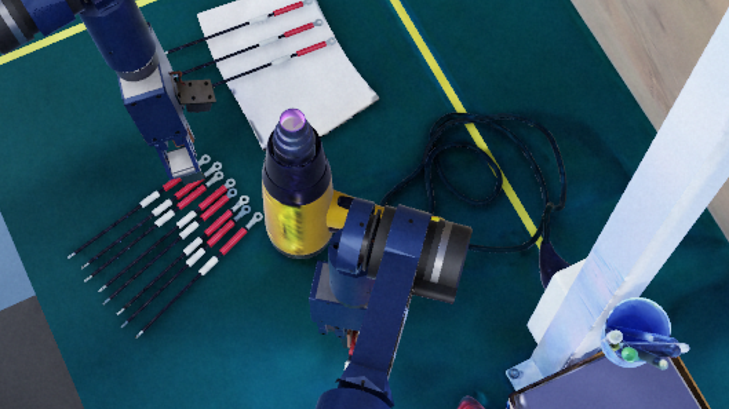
From the camera's viewpoint, the farther of pixel [658, 138] and the wire at [170, 214] is the wire at [170, 214].
Looking through the camera, the black power cord at [429, 154] is about 5 ft away.
distance from the black power cord at [429, 154] to the wire at [170, 214] is roughly 1 ft
The camera sees pixel [334, 368] at a depth of 5 ft.
The scene depth at pixel [321, 116] is 5 ft.
